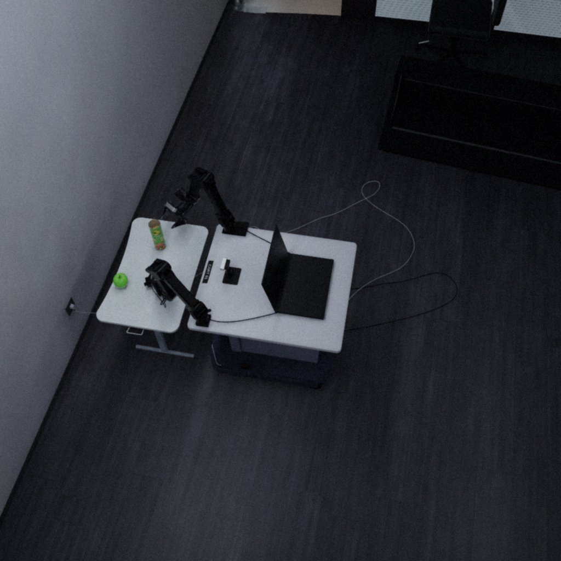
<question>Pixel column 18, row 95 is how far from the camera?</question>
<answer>3.04 metres</answer>
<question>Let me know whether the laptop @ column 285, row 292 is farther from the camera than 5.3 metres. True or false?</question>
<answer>False</answer>
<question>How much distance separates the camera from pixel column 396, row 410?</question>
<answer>3.93 metres</answer>
